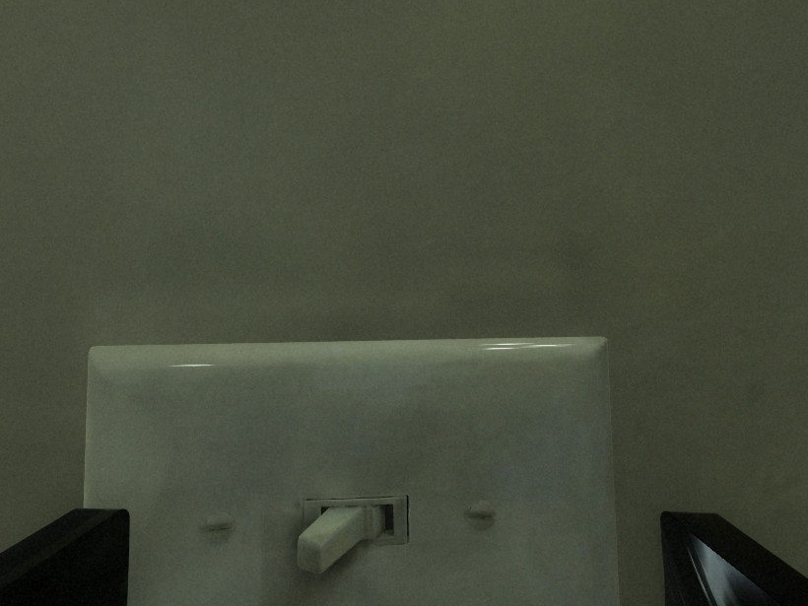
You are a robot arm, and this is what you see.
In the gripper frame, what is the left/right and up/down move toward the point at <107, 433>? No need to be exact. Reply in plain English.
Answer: Aligning the claw with the point at <107, 433> in the gripper's own frame takes 7 centimetres to the left and 1 centimetre up.
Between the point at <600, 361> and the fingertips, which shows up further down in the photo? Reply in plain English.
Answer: The fingertips are further down in the photo.
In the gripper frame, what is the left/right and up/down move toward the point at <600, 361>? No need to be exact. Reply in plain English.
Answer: Aligning the claw with the point at <600, 361> in the gripper's own frame takes 5 centimetres to the right and 3 centimetres up.
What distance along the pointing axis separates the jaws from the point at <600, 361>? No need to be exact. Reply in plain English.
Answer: In the gripper's forward direction, the gap from the tips to the point at <600, 361> measures 2 centimetres.
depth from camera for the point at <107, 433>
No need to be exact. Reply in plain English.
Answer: The distance between the lens and the point at <107, 433> is 9 centimetres.
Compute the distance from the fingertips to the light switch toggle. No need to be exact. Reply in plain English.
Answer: From the fingertips, the distance to the light switch toggle comes to 2 centimetres.
